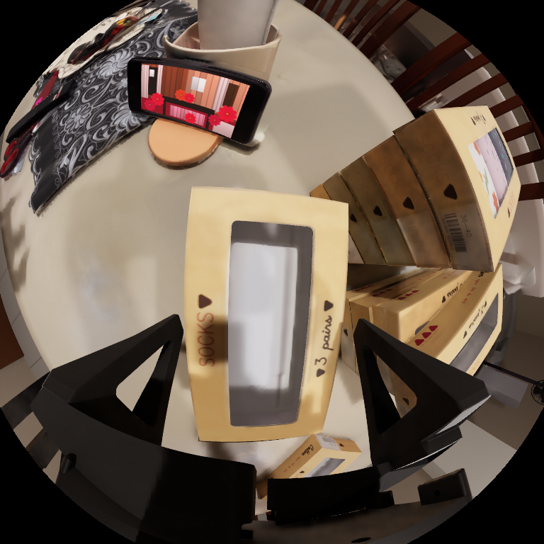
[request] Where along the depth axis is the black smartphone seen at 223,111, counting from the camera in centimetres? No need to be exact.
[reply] 16
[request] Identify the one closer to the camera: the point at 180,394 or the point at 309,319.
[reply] point at 309,319
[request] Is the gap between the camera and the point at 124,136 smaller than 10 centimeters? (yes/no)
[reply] No
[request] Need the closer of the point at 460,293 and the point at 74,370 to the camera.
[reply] point at 74,370
